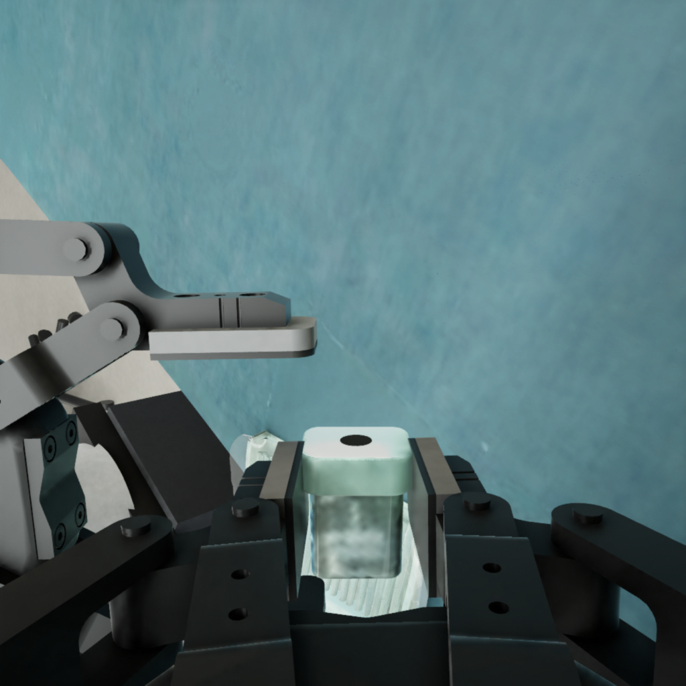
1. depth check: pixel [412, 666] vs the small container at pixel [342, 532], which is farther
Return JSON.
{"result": "small container at pixel [342, 532]"}
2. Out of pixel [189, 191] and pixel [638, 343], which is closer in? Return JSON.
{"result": "pixel [638, 343]"}
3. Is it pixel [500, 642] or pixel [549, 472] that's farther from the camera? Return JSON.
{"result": "pixel [549, 472]"}
